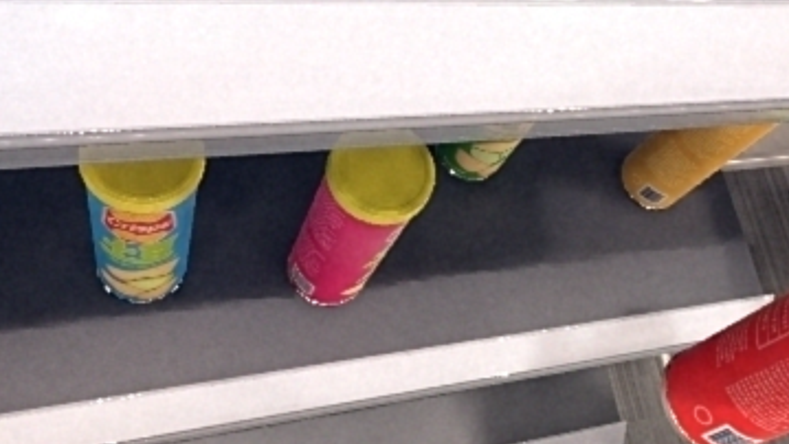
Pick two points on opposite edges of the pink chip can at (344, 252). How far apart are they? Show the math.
True span ~ 6.2 cm
Opposite edges: (301, 229), (373, 268)
Span in pixels = sqrt((373 - 301)**2 + (268 - 229)**2) = 82 px
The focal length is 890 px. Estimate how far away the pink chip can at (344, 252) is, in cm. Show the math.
Depth = focal length * true span / span in pixels = 890 * 6.2 / 82 = 67.3 cm
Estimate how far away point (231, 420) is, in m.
0.71
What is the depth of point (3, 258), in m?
0.69
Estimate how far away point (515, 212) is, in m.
0.86
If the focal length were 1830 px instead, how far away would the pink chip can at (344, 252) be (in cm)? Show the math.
Depth = focal length * true span / span in pixels = 1830 * 6.2 / 82 = 138.4 cm
